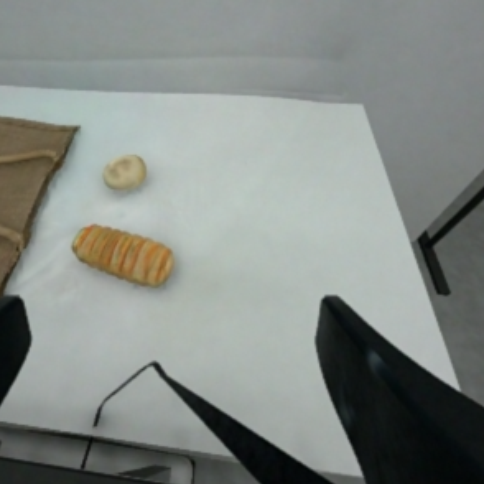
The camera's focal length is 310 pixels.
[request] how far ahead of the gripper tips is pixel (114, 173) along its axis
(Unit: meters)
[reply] 0.419m or so.
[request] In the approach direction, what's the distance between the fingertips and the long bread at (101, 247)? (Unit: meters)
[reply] Roughly 0.293m.
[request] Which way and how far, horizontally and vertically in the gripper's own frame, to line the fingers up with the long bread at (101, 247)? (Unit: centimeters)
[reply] Shift 12.6cm to the left and 14.2cm down.
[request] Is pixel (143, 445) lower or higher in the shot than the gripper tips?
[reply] Pixel (143, 445) is lower in the shot.
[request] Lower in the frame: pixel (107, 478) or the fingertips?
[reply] Pixel (107, 478) is lower in the frame.
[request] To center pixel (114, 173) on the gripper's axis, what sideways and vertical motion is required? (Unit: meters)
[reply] Shift 0.132m to the left and 0.074m down.
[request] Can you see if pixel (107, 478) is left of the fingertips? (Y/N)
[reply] Y
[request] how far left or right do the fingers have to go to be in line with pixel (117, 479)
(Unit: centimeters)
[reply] Probably 5.6cm to the left.
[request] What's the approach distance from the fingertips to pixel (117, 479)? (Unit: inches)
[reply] Something like 2.5in.
